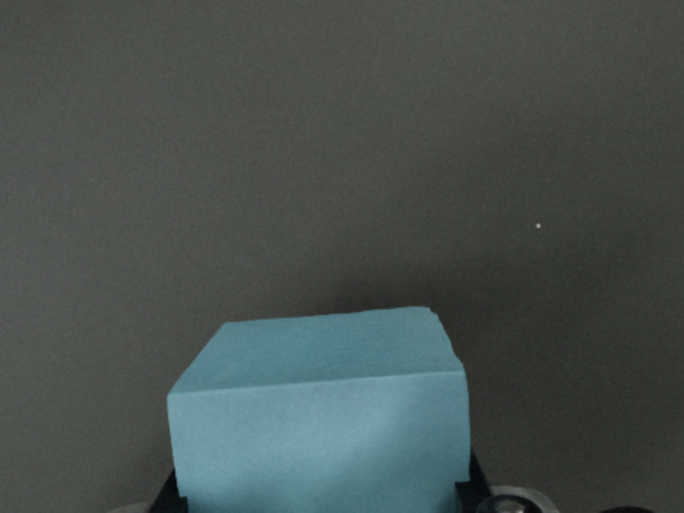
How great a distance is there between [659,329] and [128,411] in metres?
0.23

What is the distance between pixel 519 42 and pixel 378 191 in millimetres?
91

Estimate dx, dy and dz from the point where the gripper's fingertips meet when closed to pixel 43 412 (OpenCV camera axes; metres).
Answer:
(-0.115, 0.007, 0.079)

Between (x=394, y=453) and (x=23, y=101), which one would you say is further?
(x=23, y=101)

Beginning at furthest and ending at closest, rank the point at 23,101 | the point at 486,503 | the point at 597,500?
the point at 597,500, the point at 23,101, the point at 486,503

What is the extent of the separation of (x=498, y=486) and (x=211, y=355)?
7.0 cm

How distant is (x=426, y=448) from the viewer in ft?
0.40

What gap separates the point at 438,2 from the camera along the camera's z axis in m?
0.25

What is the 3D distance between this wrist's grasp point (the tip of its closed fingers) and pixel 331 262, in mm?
105

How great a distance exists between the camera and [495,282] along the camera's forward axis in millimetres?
255

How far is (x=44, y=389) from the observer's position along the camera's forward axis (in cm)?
23.6

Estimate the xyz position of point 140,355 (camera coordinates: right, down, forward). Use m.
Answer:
(-0.080, 0.040, 0.239)

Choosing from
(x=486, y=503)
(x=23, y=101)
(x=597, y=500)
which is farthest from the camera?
(x=597, y=500)

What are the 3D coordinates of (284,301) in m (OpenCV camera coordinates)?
(-0.024, 0.018, 0.246)

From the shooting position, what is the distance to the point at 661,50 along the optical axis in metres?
0.26

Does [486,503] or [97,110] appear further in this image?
[97,110]

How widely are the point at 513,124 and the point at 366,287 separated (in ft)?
0.31

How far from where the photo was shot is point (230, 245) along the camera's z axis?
0.24 meters

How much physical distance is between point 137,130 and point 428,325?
15.1 cm

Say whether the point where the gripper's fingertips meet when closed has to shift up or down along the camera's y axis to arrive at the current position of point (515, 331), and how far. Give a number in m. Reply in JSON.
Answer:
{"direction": "up", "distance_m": 0.022}

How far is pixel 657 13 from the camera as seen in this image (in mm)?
264

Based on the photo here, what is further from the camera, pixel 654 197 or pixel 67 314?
pixel 654 197

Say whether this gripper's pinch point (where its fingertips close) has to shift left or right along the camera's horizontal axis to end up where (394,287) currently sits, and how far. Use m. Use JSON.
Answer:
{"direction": "right", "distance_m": 0.024}

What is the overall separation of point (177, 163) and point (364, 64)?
87mm

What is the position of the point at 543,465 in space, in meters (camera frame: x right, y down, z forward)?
(0.088, 0.091, 0.258)

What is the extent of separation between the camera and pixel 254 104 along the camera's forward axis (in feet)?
0.80

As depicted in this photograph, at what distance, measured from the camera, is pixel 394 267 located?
0.25 metres
